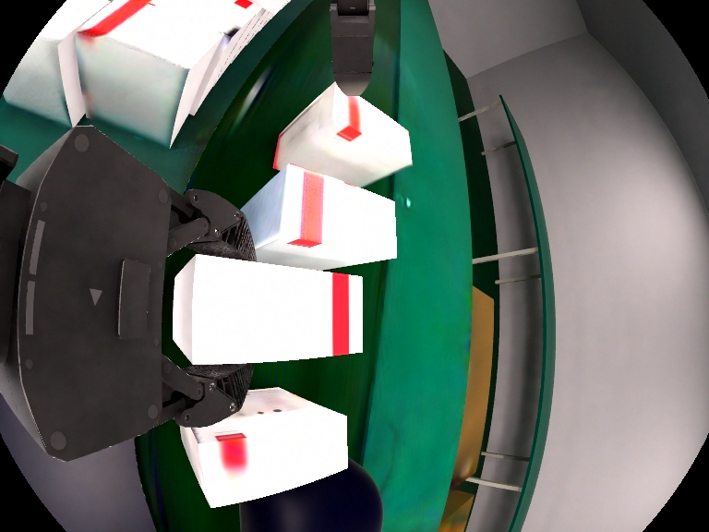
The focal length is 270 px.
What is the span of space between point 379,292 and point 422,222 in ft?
0.69

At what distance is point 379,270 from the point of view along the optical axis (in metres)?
0.46

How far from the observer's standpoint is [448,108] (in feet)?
2.89

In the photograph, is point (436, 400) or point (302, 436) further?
point (436, 400)

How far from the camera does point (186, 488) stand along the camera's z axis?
0.621 feet

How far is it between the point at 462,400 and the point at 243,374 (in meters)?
0.64

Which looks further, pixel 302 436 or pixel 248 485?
pixel 302 436

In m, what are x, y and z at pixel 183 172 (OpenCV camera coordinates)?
(-0.194, -0.106, 0.250)

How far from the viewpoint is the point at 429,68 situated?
0.87 metres

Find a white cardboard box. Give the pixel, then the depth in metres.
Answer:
(318, 325), 0.185 metres

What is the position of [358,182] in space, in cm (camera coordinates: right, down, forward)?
(0.6, -12.4, 38.7)

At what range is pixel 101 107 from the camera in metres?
0.15

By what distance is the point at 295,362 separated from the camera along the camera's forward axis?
326 mm

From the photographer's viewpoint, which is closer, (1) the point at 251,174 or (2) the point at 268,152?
(1) the point at 251,174

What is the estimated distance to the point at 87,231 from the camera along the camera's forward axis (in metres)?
0.04

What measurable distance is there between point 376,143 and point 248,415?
311 millimetres

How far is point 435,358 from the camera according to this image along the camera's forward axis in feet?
1.75

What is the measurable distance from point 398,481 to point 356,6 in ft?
2.14
